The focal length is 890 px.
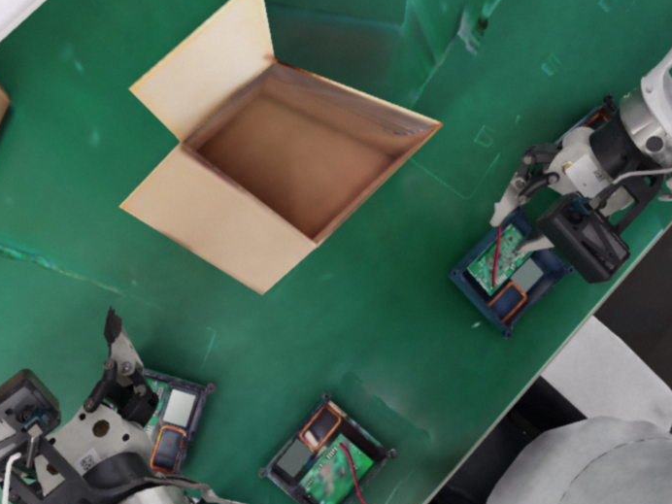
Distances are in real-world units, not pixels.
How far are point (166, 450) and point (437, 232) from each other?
33.8cm

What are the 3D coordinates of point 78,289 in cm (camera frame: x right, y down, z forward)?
(-24.1, 3.5, 82.8)

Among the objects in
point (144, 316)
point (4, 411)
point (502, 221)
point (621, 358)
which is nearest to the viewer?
point (4, 411)

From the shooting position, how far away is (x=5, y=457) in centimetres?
52.6

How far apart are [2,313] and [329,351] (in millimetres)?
309

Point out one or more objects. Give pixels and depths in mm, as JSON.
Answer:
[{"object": "open cardboard box", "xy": [300, 165], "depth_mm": 869}]

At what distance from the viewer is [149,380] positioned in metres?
0.817

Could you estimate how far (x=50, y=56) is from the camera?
833 millimetres

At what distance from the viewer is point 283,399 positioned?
858mm

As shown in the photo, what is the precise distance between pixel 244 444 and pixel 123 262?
0.682ft

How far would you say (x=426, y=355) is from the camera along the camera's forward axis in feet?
2.908

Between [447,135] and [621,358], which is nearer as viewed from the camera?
[447,135]

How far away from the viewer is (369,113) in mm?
785

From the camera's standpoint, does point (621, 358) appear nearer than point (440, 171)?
No

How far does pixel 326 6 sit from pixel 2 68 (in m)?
0.318

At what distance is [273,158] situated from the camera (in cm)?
86.4

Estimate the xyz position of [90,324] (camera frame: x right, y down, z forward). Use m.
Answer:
(-0.230, 0.068, 0.828)

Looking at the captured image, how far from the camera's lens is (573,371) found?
1.380 m
